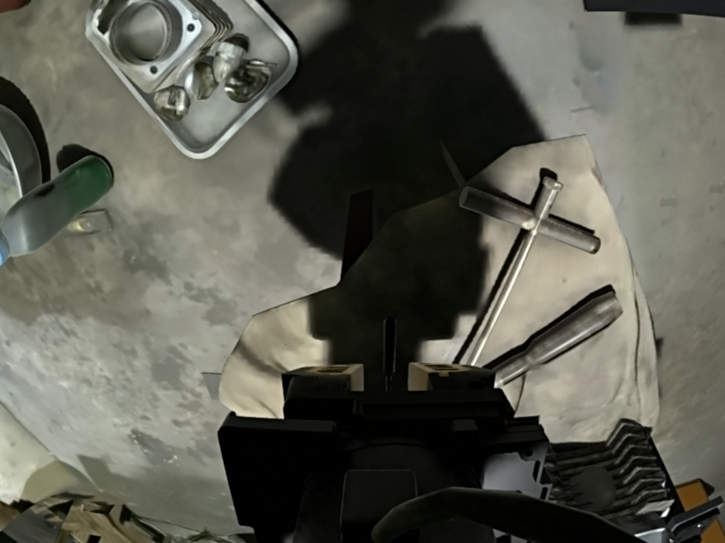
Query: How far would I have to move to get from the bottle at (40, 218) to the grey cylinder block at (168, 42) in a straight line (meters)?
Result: 0.24 m
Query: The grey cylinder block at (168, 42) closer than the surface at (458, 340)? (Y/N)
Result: N
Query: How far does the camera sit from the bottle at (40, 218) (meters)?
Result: 0.38 m
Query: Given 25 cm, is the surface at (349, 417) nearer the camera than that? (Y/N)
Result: Y
